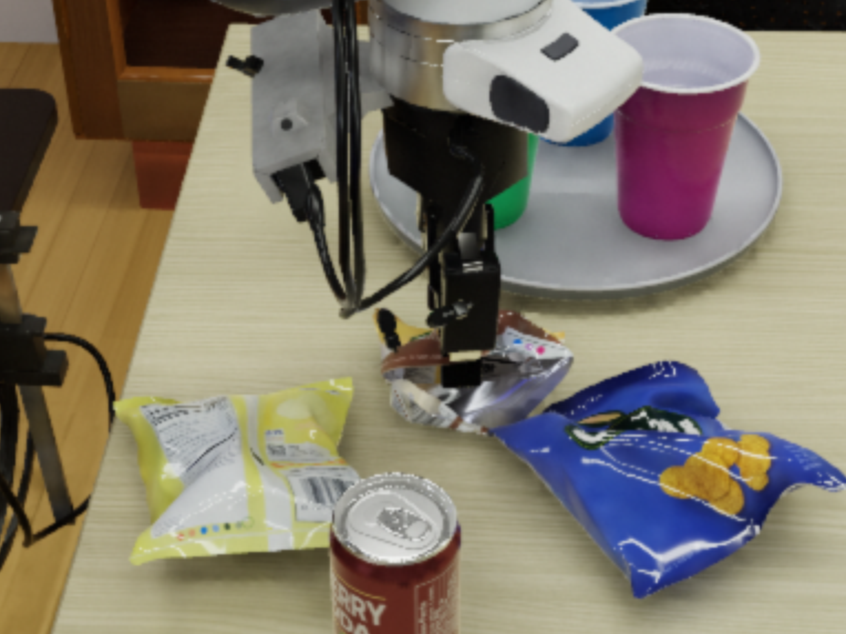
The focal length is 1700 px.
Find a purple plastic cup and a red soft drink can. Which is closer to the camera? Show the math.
Purple plastic cup: pixel (696, 83), depth ≈ 105.3 cm
Red soft drink can: pixel (382, 566), depth ≈ 71.1 cm
Compare the depths: 71.1 < 105.3
Answer: red soft drink can
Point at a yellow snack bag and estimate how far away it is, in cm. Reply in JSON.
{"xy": [209, 479], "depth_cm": 81.7}
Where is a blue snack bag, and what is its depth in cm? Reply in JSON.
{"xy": [665, 475], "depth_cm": 83.9}
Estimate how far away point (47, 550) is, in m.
1.833
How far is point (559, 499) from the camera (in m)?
0.866
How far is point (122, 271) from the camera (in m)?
2.226
